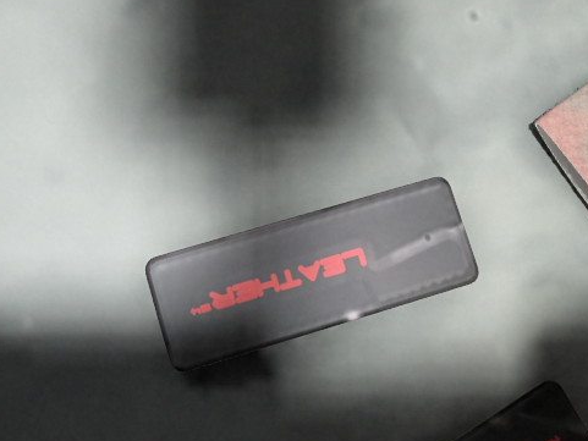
Prompt: Estimate the real-world distance between the spot at pixel 316,364 and the leather tag seen at 258,276. No need to be exact. Tell me briefly.
Response: About 0.02 metres, straight-line.

Prompt: Please tell me the depth of the leather tag seen at 258,276 as seen from the camera. No need to be exact. Tell me briefly.
Response: 0.16 metres.

Prompt: What is the depth value of the spot at pixel 415,390? No need to be exact. Tell me briefly.
Response: About 0.17 metres from the camera.

Prompt: Where along the depth axis is the spot at pixel 124,67, counting from the camera? No need to be exact. Tell me briefly.
Response: 0.17 metres or so.

Prompt: From this vantage point, how far off is the spot at pixel 157,435? No need to be exact. Tell me briefly.
Response: 0.16 metres, roughly.

Prompt: What's the camera's distance to the spot at pixel 62,430? No need to be exact. Tell me briefly.
Response: Roughly 0.16 metres.

